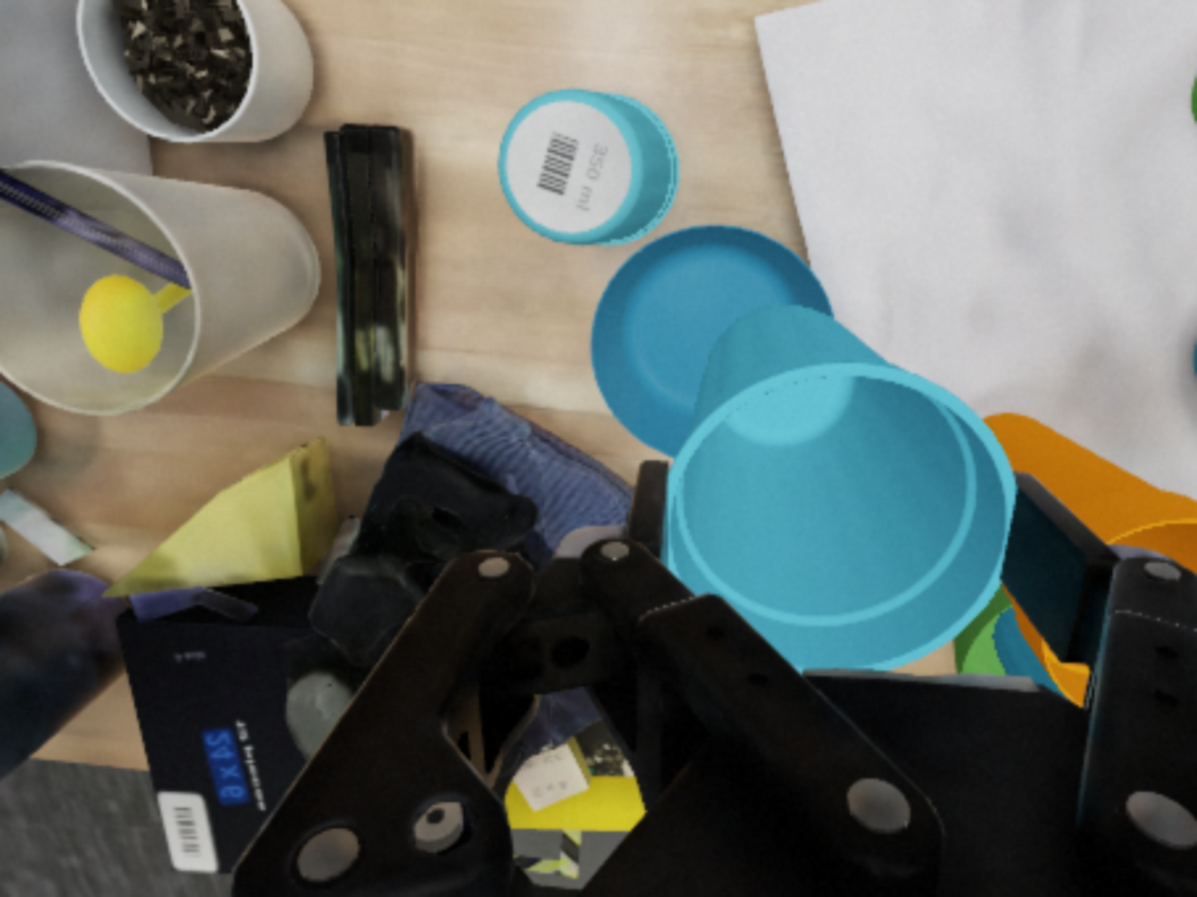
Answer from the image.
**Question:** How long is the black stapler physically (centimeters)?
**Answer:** 15.8

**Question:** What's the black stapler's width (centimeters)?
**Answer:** 4.0

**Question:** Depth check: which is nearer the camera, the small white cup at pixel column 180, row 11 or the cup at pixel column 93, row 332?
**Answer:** cup

